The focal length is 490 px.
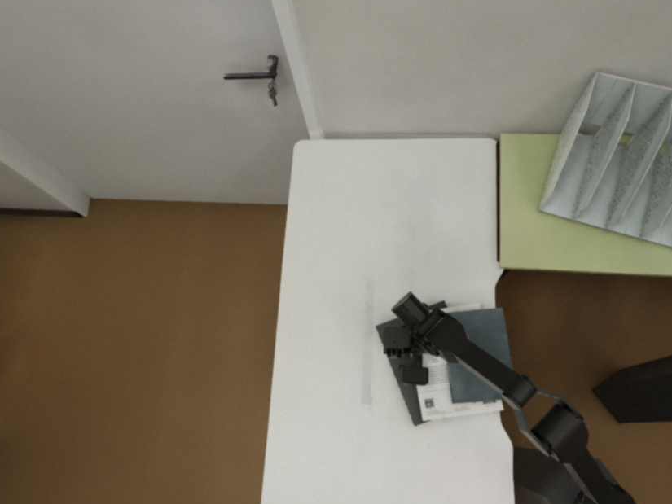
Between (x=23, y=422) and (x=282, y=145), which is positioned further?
(x=23, y=422)

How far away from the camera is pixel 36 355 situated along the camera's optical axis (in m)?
2.084

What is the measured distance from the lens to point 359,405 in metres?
1.191

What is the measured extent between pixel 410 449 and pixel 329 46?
0.958m

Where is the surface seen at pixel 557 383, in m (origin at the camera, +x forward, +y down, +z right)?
(1.814, 0.498, 0.828)

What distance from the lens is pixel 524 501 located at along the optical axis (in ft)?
4.267

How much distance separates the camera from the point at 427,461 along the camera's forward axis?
1131mm

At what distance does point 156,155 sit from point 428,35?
118.0cm

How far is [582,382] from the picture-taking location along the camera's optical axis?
1.807 metres

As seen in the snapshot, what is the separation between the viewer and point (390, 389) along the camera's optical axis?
47.12 inches

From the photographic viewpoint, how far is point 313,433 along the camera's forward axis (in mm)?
1180

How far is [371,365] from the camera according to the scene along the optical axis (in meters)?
1.222

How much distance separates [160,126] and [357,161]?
2.396ft

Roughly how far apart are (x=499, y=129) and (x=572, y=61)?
28.4cm

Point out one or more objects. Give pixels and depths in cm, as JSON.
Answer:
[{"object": "desk file rack", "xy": [619, 177], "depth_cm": 128.3}]

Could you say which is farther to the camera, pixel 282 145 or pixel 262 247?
pixel 262 247

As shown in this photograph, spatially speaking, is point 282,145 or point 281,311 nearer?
point 281,311

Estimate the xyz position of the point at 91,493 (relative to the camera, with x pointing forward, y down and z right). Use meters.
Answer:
(1.859, 0.949, -0.954)
